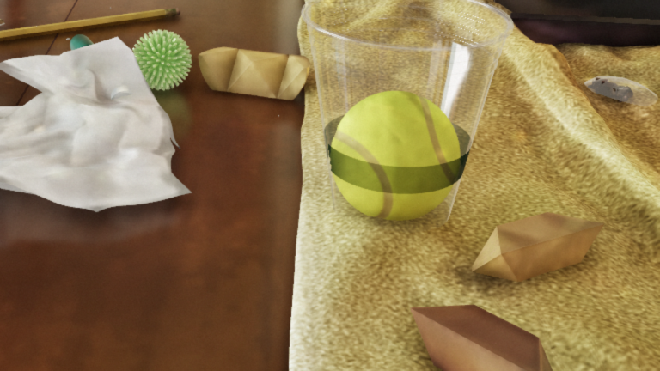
(1) I need the actual distance from the tan faceted block at pixel [221, 61] to the yellow pencil at pixel [143, 15], not the on-screen one. Report lengths in inches. Reply in plain English.
Solution: The estimated distance from the yellow pencil at pixel [143, 15] to the tan faceted block at pixel [221, 61] is 6.3 inches.
(2) I need the actual distance from the green spiky ball at pixel [165, 48] to the white crumpled paper towel at pixel [106, 152], not the on-screen one. Report lengths in inches. Reply in plain English.
Solution: The estimated distance from the white crumpled paper towel at pixel [106, 152] to the green spiky ball at pixel [165, 48] is 5.0 inches.
(3) Nearer to camera: the yellow pencil, or the green spiky ball? Reply in plain English.
Solution: The nearer to the camera, of the yellow pencil and the green spiky ball, is the green spiky ball.
(4) will need to grip the tan faceted block at pixel [221, 61], how wide is it
Report lengths in inches. Reply in plain English.
Solution: The breadth of the tan faceted block at pixel [221, 61] is about 1.2 inches.
